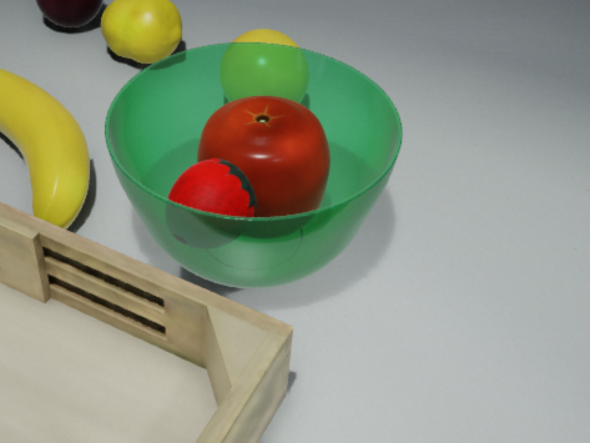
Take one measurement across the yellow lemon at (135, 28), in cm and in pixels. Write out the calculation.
Actual span ≈ 5.8 cm
Opposite edges: (101, 28), (182, 28)
Span in the image = 182 − 101 = 81 px
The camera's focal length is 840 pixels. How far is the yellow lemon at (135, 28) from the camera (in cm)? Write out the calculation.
Depth = focal length × actual span / span in the image = 840 × 5.8 / 81 = 60.1 cm
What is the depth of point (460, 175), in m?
0.53
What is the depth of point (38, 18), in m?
0.65
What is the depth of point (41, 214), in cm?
46.0
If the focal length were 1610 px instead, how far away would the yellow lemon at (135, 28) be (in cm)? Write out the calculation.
Depth = focal length × actual span / span in the image = 1610 × 5.8 / 81 = 115.3 cm
